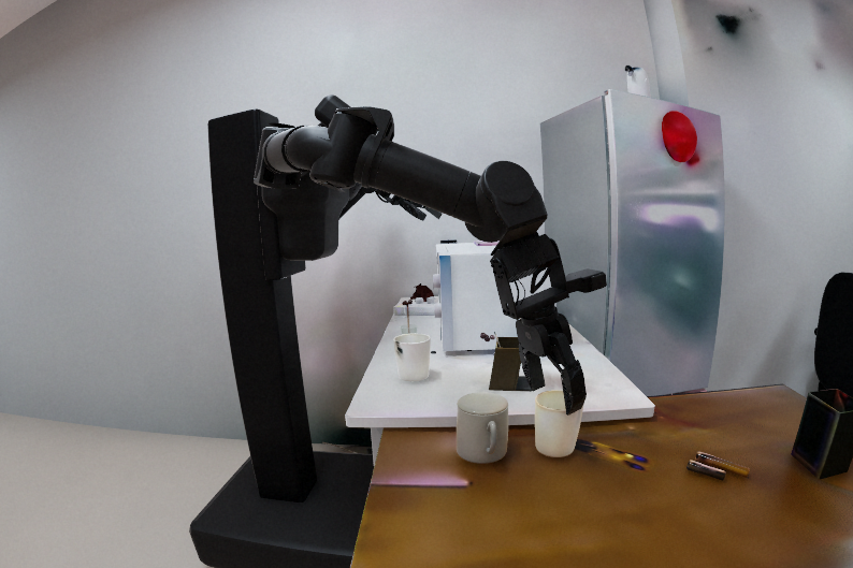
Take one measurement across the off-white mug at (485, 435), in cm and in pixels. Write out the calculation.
Physical size ≈ 8.2 cm
Opposite edges: (456, 435), (508, 435)
Size in pixels = 508 - 456 = 52 px
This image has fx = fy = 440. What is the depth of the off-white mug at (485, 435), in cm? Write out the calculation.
Depth = focal length · physical size / size in pixels = 440 · 8.2 / 52 = 69.4 cm
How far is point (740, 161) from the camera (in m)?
1.319
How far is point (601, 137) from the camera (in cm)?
113.5
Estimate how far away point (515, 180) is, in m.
0.538
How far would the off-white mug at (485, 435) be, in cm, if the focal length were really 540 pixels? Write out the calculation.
Depth = focal length · physical size / size in pixels = 540 · 8.2 / 52 = 85.2 cm
